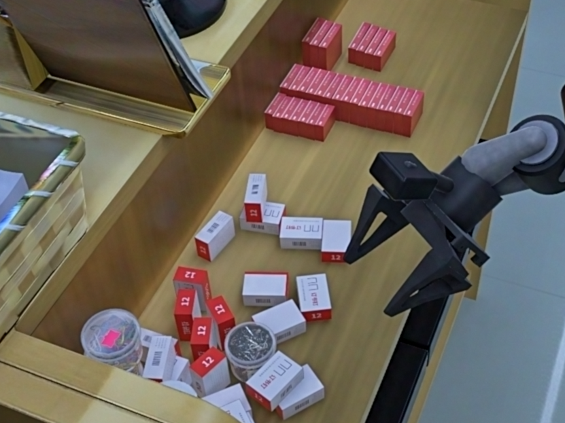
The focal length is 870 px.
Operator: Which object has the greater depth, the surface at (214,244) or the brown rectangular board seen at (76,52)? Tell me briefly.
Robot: The surface at (214,244).
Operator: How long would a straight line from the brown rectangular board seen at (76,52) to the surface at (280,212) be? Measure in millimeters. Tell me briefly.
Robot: It comes to 421 millimetres.
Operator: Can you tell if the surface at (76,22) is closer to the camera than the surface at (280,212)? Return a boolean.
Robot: true
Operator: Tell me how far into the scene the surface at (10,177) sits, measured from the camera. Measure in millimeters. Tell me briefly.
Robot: Depth: 636 millimetres.
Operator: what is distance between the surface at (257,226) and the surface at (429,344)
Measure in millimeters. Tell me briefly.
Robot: Somewhere around 343 millimetres.
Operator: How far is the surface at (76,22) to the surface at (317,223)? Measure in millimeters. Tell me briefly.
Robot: That's roughly 474 millimetres.
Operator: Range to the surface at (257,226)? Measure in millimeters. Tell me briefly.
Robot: The camera is 1102 millimetres from the surface at (257,226).
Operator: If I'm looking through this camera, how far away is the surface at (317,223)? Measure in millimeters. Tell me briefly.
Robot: The surface at (317,223) sits about 1086 millimetres away.
